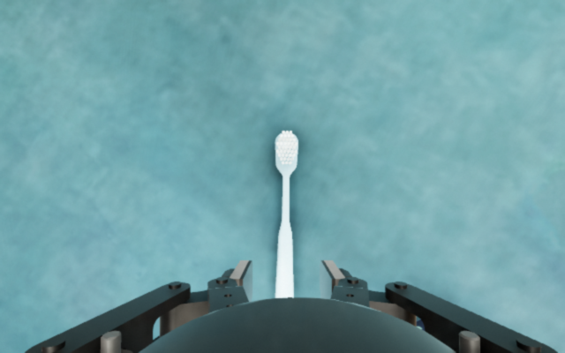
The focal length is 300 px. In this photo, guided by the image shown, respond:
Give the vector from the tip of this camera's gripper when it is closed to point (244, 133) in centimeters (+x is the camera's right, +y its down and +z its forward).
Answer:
(-3.1, -9.1, 6.1)

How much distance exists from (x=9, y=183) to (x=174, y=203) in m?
0.13

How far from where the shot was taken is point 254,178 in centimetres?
22.7

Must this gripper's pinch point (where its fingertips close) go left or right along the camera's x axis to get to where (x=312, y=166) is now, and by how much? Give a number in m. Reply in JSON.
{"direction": "right", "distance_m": 0.020}

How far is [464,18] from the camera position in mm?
231

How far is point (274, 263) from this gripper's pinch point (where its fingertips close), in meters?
0.06

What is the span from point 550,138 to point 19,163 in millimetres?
405

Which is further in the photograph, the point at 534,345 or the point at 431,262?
the point at 431,262

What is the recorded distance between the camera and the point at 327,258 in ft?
0.74

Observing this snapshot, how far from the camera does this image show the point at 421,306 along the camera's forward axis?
0.10 m

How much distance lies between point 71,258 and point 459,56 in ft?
1.09

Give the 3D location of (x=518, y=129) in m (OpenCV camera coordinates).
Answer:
(0.181, -0.036, 0.229)

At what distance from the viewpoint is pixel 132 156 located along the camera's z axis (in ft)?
0.74

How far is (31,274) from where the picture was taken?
0.733 ft

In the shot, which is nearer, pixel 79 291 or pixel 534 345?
pixel 534 345

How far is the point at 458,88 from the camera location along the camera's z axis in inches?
9.04

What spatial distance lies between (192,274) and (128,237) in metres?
0.06

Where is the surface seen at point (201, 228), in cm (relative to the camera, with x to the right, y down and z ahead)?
(-6.1, 3.9, 22.5)

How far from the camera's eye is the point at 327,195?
22.7 centimetres

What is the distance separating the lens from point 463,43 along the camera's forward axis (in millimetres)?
231

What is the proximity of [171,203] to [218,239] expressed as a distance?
4.5 centimetres

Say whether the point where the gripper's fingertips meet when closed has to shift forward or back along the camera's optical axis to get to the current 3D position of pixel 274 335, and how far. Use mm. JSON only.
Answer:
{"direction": "back", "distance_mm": 134}

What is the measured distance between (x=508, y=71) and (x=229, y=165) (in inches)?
8.91

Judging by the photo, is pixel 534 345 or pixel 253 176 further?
pixel 253 176

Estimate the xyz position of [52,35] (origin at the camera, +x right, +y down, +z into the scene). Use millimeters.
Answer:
(-177, -108, 229)
